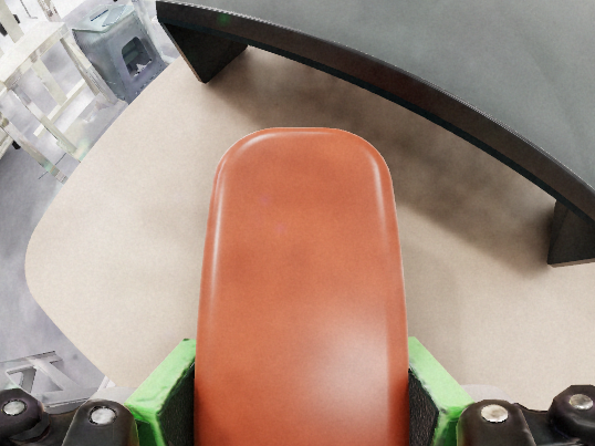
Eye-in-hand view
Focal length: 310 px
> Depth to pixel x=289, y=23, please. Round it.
~9 cm
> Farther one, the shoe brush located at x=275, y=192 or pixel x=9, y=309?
pixel x=9, y=309
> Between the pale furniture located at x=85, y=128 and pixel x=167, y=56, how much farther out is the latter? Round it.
~57 cm
